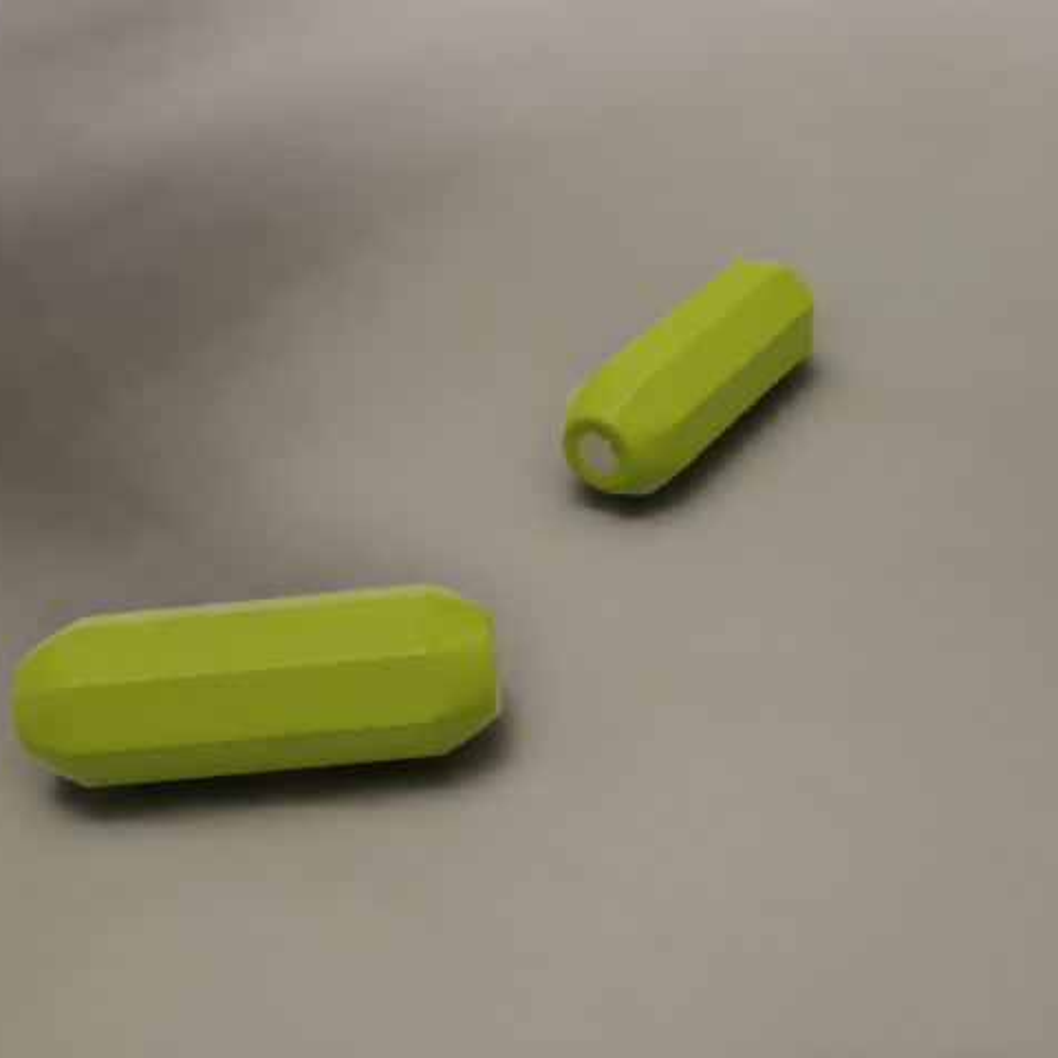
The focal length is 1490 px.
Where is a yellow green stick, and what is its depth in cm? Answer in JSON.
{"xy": [214, 679], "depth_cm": 15.1}
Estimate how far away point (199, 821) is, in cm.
15.7
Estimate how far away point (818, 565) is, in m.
0.183
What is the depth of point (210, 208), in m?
0.310
